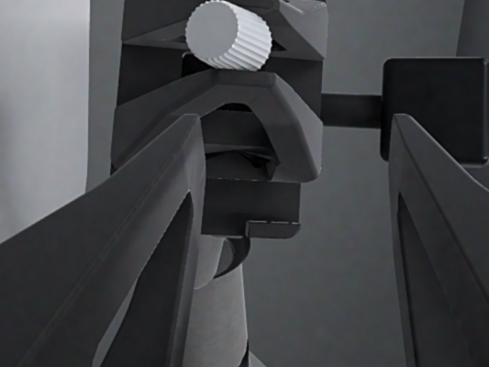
Tell me whether the white tube cap or pixel <296, 221> is closer to the end effector's fingertips. Return JSON.
Answer:
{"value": "white tube cap"}
